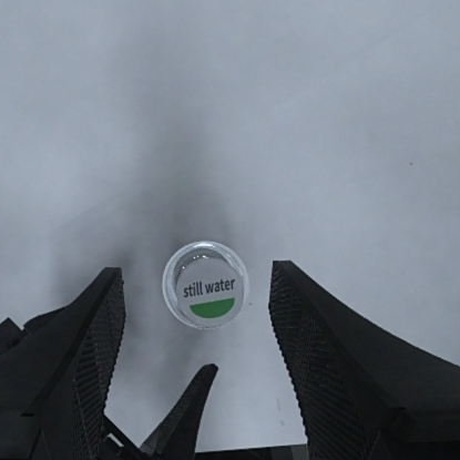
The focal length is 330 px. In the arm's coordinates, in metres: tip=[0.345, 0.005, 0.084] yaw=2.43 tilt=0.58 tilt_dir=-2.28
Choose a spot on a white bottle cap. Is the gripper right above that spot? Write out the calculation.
White bottle cap: pixel (212, 279)
Spot straight below the gripper: (196, 284)
Offset right in the picture ~ 0.007 m
Offset up in the picture ~ 0.002 m
Picture right, in the arm's axes = (cos(yaw), sin(yaw)) = (cos(2.43), sin(2.43)) = (-0.757, 0.653)
Picture up, in the arm's axes = (-sin(yaw), cos(yaw)) = (-0.653, -0.757)
Move = offset right * picture right + offset up * picture up = 0.007 * (-0.757, 0.653) + 0.002 * (-0.653, -0.757) = (-0.007, 0.003) m
Target = tip + move = (0.345, 0.005) + (-0.007, 0.003) = (0.338, 0.008) m
Length of the move = sqrt((-0.007)**2 + 0.003**2) = 0.008 m
Lined up (within 0.02 m)? 0.008 < 0.02, so yes
